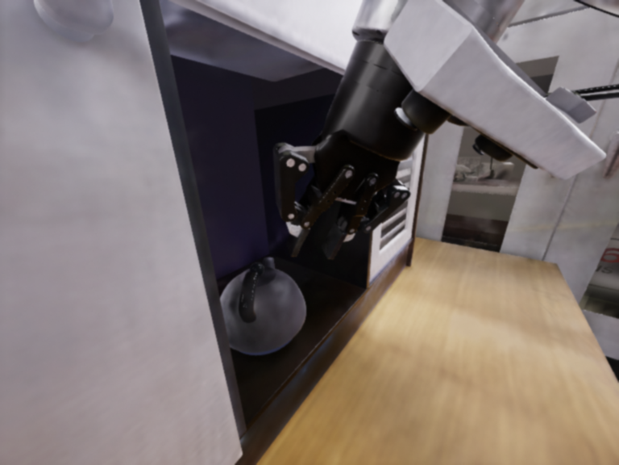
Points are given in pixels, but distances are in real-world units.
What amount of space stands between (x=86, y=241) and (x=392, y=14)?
184mm

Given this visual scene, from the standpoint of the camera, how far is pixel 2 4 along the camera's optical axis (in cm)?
7.1

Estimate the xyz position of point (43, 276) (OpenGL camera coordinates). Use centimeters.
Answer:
(-10.5, -1.7, -8.9)

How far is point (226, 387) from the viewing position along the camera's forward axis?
0.174 m

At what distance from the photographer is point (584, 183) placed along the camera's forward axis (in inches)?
26.31

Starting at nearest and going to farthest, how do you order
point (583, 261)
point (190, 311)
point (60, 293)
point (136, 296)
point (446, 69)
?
point (446, 69) < point (60, 293) < point (136, 296) < point (190, 311) < point (583, 261)

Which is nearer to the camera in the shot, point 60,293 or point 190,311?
point 60,293

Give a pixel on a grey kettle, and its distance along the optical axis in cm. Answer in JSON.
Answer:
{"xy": [279, 307], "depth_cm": 28.0}

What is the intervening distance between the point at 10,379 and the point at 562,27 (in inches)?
44.83

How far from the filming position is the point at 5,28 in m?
0.072

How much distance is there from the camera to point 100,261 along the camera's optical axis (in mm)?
102

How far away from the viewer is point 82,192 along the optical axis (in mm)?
93

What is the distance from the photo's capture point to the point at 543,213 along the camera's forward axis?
738 mm

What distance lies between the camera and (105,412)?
115 mm

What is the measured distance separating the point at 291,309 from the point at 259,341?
0.171 feet

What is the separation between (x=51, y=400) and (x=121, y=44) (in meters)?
0.155

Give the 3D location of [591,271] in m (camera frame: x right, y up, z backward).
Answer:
(0.893, -0.124, -0.713)

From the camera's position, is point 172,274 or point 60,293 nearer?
point 60,293
